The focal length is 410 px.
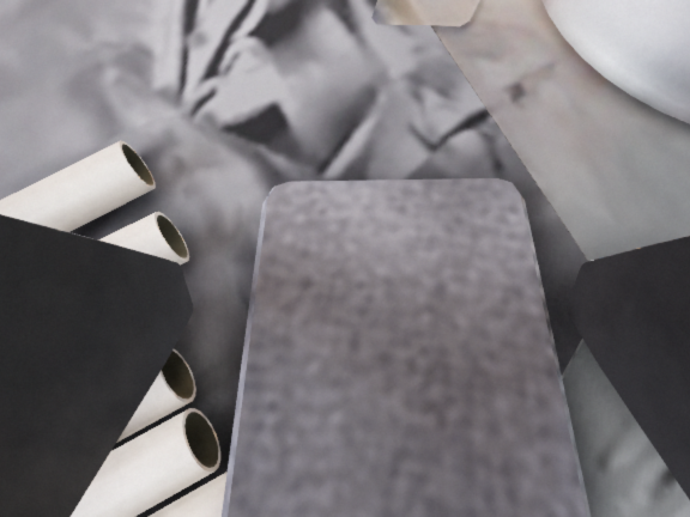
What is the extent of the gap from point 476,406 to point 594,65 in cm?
9.3

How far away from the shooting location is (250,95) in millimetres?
115

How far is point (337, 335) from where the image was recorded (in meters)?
0.077

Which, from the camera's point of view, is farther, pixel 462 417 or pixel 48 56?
pixel 48 56

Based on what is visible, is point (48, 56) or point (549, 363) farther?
point (48, 56)

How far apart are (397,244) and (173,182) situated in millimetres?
63

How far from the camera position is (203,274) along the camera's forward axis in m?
0.100

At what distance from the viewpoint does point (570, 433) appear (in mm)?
67

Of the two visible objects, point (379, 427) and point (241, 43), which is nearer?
point (379, 427)

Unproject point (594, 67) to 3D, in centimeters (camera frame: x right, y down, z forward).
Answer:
(6.5, -5.0, 10.3)

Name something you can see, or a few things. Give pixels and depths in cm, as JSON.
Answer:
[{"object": "beige rod", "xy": [117, 182], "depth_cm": 9.7}]

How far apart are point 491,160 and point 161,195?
0.277 ft

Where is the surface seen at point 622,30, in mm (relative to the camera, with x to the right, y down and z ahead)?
(68, -56, 96)

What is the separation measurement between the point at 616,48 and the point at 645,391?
86mm

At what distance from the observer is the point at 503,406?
69mm

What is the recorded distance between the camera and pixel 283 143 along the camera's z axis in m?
0.109

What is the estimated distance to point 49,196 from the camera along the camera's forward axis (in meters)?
0.096

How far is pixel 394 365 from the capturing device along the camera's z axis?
7.4 cm
